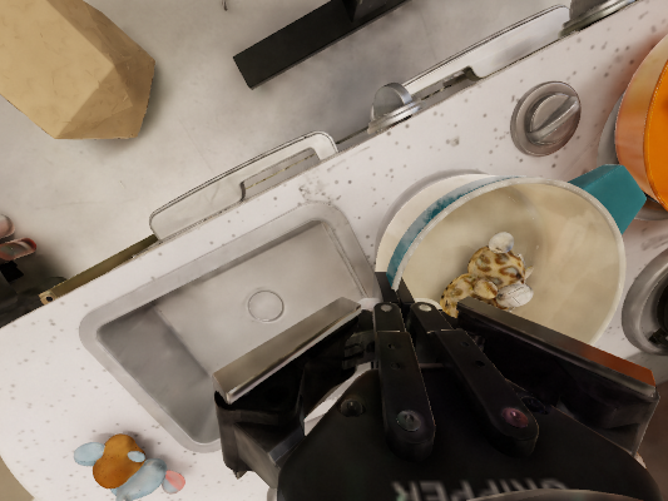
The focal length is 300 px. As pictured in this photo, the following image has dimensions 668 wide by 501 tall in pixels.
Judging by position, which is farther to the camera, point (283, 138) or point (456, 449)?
point (283, 138)

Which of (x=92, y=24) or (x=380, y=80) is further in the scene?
(x=380, y=80)

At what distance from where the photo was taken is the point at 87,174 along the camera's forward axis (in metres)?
0.76

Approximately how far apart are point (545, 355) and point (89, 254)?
3.340 ft

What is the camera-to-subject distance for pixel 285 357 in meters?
0.09

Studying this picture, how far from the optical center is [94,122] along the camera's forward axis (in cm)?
58.9

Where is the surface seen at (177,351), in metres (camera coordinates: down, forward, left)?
(0.111, 0.340, 0.172)

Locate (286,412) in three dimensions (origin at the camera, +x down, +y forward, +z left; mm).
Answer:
(41, 77, 12)

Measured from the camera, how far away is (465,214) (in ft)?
0.63

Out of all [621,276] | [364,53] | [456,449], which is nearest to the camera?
[456,449]

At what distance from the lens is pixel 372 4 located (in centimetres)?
58.4

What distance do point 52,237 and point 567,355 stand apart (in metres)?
1.07

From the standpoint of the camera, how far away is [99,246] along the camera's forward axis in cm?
81.7

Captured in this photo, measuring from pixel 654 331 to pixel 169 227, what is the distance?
1.783ft

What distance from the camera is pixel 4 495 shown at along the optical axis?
733mm

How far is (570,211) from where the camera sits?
0.517ft

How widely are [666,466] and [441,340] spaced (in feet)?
1.24

